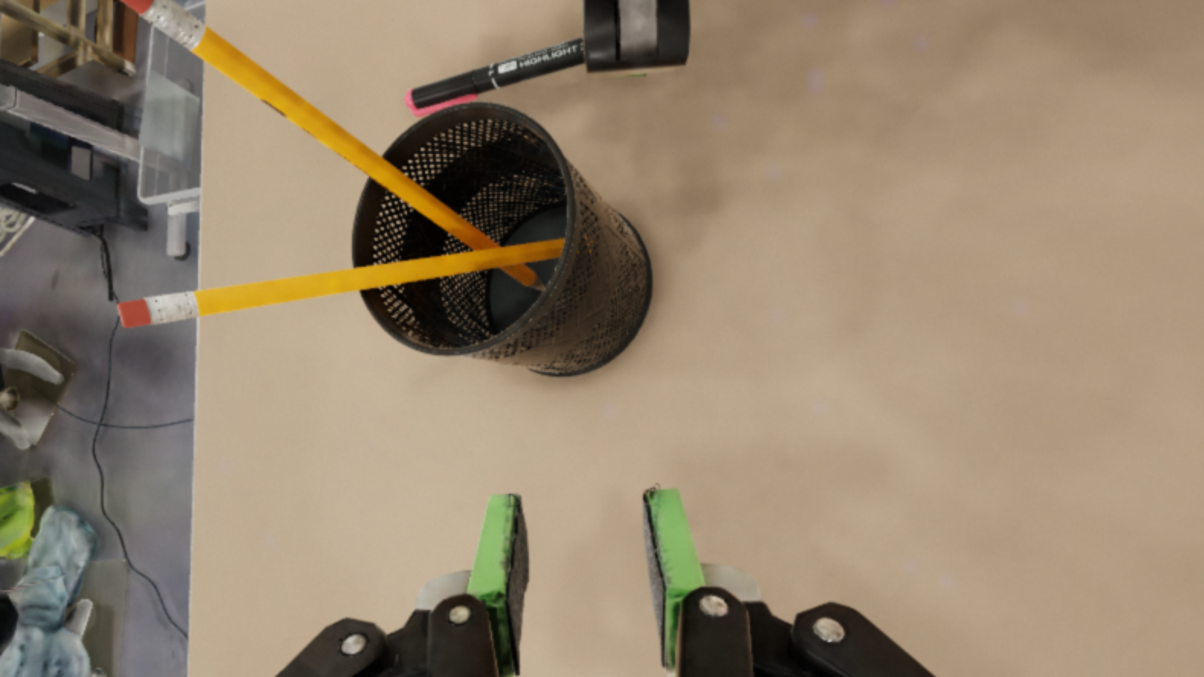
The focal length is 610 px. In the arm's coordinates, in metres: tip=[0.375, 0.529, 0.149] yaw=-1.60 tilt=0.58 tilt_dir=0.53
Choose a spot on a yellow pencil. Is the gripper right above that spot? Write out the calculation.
Yellow pencil: at (238, 293)
Where the gripper would land: (670, 486)
Offset right in the picture ~ -0.092 m
Offset up in the picture ~ 0.069 m
Picture right, in the arm's axes = (cos(yaw), sin(yaw)) = (cos(-1.60), sin(-1.60)) = (-0.029, -1.000)
Picture up, in the arm's axes = (-sin(yaw), cos(yaw)) = (1.000, -0.029)
Move = offset right * picture right + offset up * picture up = -0.092 * (-0.029, -1.000) + 0.069 * (1.000, -0.029) = (0.072, 0.090) m
Target = tip + move = (0.375, 0.529) + (0.072, 0.090) = (0.447, 0.619) m
Distance to move = sqrt(0.072**2 + 0.090**2) = 0.115 m
Lined up (within 0.02 m)? 0.115 >= 0.02, so no
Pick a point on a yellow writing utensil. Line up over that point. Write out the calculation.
Yellow writing utensil: at (322, 128)
Where the gripper would land: (670, 486)
Offset right in the picture ~ -0.068 m
Offset up in the picture ~ 0.117 m
Picture right, in the arm's axes = (cos(yaw), sin(yaw)) = (cos(-1.60), sin(-1.60)) = (-0.029, -1.000)
Picture up, in the arm's axes = (-sin(yaw), cos(yaw)) = (1.000, -0.029)
Move = offset right * picture right + offset up * picture up = -0.068 * (-0.029, -1.000) + 0.117 * (1.000, -0.029) = (0.119, 0.065) m
Target = tip + move = (0.375, 0.529) + (0.119, 0.065) = (0.494, 0.594) m
Distance to move = sqrt(0.119**2 + 0.065**2) = 0.136 m
Lined up before moving (within 0.02 m)? 0.136 >= 0.02, so no
